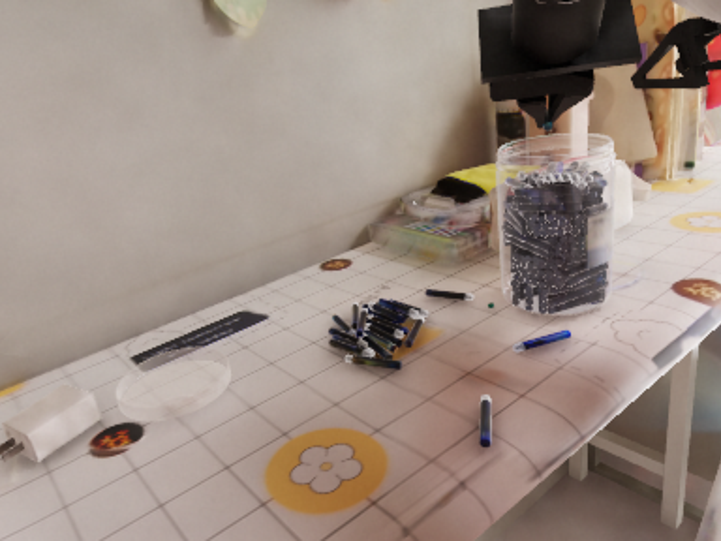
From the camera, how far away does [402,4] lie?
2.468 feet

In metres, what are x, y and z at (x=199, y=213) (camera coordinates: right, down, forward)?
(-0.181, -0.065, 0.620)

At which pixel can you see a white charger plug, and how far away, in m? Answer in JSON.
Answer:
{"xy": [64, 417], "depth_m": 0.423}

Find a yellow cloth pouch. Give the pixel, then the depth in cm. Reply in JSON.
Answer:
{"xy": [479, 181], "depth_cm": 75.9}

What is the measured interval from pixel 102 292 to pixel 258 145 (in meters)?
0.240

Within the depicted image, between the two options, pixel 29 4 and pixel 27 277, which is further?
pixel 27 277

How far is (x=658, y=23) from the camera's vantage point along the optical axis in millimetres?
817

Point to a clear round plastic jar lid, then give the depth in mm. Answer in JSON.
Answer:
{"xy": [177, 384], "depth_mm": 491}

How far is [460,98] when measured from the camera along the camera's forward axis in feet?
2.828

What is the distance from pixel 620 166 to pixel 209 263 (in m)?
0.515

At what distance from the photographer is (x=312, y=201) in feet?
2.359

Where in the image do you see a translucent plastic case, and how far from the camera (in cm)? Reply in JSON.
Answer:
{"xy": [442, 213], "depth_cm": 72.1}

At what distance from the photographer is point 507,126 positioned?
0.869 m

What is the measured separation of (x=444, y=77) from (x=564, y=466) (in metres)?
0.963

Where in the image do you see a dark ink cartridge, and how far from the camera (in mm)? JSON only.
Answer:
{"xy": [487, 412], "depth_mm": 393}

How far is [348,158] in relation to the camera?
743 mm

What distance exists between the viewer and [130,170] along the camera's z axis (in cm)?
56.2

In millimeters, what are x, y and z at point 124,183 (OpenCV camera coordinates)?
(-241, -89, 560)

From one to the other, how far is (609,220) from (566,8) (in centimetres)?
21.0

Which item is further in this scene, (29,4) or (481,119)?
(481,119)

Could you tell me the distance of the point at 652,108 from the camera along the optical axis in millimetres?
868

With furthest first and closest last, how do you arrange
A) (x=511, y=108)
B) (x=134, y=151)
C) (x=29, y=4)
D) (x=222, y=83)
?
(x=511, y=108) > (x=222, y=83) > (x=134, y=151) > (x=29, y=4)
